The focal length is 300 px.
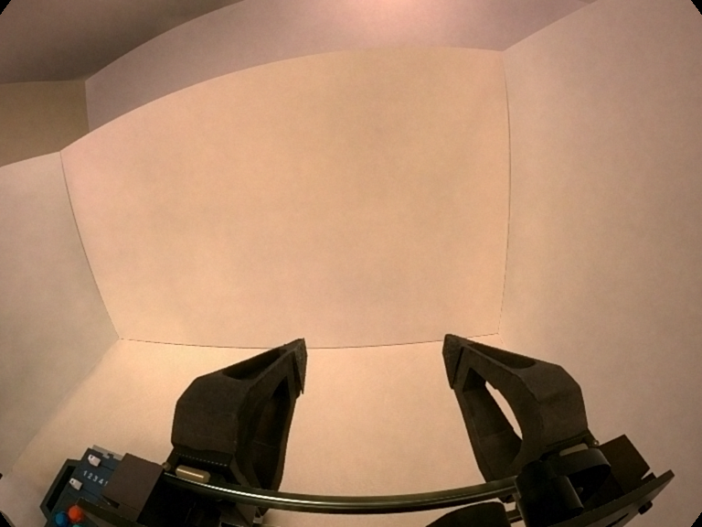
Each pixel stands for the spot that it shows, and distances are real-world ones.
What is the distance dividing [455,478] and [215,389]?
0.433m

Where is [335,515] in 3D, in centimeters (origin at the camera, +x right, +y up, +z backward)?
(-2.2, -35.2, -30.9)

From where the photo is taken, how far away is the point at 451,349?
0.131 metres

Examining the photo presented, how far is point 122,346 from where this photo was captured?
70.2 cm

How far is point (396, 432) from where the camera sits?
440 millimetres

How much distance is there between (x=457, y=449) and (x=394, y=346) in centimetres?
29.4

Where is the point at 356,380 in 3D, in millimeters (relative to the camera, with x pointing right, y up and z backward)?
(10, -235, -567)

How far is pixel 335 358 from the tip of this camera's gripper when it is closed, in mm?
527

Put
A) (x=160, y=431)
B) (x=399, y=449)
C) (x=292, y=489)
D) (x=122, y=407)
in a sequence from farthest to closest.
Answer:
(x=122, y=407) → (x=160, y=431) → (x=399, y=449) → (x=292, y=489)

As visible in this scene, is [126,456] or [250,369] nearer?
[126,456]

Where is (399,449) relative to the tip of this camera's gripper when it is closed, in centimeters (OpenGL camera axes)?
(6.6, -25.3, -26.9)

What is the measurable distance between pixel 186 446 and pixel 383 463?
426 millimetres

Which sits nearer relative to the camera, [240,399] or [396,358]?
[240,399]

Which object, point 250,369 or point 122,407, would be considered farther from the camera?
point 122,407

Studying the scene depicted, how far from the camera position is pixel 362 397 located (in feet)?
1.714

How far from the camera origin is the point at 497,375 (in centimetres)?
8.9

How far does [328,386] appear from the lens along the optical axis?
0.557 meters

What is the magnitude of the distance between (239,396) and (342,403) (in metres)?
0.489

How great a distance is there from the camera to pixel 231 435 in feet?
0.222

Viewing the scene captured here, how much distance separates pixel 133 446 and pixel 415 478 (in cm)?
52.8

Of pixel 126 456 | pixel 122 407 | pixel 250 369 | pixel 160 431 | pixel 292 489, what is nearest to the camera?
pixel 126 456

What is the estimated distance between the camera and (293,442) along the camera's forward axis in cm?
43.6

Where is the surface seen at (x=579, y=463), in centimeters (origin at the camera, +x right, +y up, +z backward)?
(5.0, -4.3, -4.0)

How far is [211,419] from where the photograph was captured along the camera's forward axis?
0.068 m

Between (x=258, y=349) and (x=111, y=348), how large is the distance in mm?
526

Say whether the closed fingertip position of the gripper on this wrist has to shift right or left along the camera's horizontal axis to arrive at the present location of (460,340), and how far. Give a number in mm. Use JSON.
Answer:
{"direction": "right", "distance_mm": 38}

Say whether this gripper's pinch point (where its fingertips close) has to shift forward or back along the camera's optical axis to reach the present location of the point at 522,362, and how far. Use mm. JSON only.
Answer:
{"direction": "back", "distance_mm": 44}
